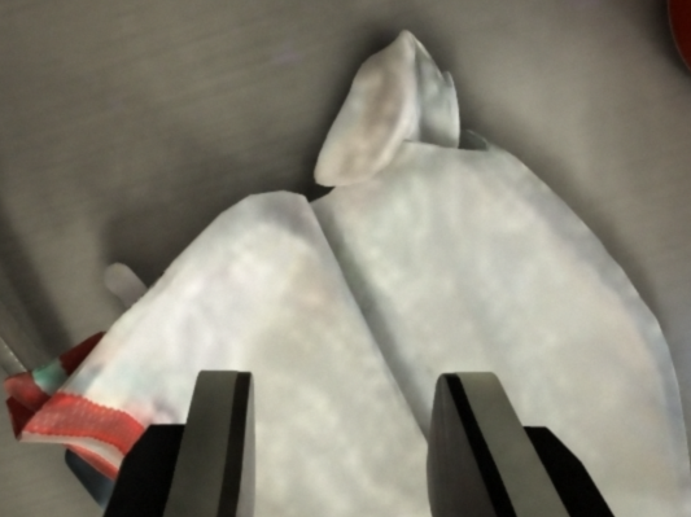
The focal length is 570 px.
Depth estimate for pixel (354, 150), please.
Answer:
around 6.2 inches
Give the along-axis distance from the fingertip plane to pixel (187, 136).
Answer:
around 4.2 inches
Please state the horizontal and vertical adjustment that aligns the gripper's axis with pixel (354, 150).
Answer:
right by 0.4 inches, up by 0.5 inches
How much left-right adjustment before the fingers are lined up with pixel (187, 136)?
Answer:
left by 1.5 inches
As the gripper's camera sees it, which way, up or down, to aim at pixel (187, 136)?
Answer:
up
